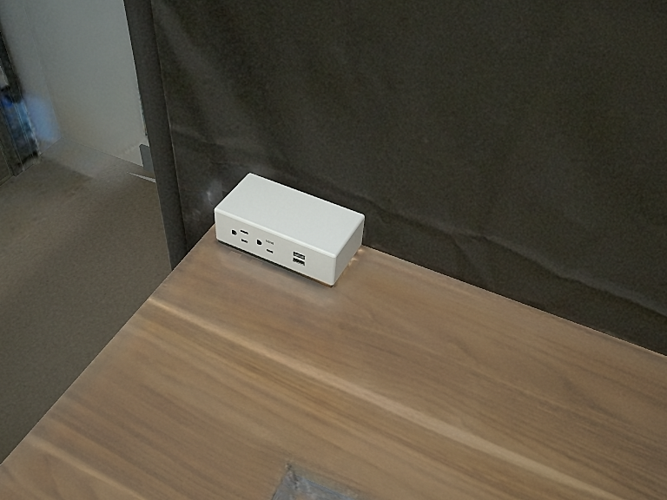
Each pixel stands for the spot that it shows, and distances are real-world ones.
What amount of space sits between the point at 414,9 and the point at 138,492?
0.44 m

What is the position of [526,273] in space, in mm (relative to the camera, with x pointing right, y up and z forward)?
(189, -23, 688)

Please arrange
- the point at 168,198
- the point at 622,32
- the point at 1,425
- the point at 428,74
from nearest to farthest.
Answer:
the point at 622,32
the point at 428,74
the point at 168,198
the point at 1,425

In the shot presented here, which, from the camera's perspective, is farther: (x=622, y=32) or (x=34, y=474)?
(x=34, y=474)

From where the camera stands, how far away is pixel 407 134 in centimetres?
63.9

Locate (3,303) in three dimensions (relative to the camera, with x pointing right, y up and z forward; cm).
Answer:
(-83.5, -13.5, 177.4)

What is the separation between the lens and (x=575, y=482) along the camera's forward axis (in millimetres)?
583

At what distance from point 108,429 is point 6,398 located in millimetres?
1149

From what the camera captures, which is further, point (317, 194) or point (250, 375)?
point (317, 194)

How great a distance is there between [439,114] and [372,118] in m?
0.07

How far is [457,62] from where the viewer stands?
22.31 inches

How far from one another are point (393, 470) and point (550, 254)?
0.24 m

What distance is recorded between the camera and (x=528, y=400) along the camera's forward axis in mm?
636

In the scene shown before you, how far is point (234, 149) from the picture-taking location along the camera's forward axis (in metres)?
0.76

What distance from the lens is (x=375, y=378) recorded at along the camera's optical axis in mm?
645

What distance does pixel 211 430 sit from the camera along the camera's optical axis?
0.60 meters

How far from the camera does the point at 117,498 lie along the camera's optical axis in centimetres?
55.5
